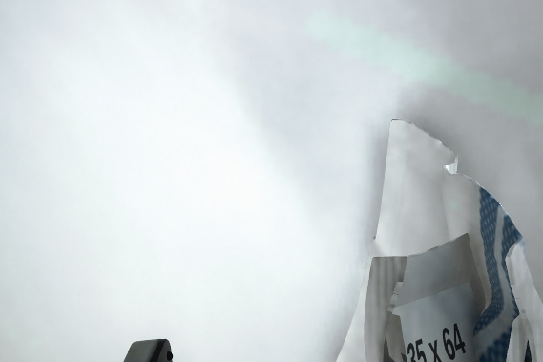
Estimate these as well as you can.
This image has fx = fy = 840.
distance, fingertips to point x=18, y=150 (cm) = 11.3
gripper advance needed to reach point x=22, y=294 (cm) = 6.0
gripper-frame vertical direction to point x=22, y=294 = down
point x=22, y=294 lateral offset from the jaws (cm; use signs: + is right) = -9.9
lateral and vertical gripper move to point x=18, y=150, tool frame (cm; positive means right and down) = (-9.4, -2.1)
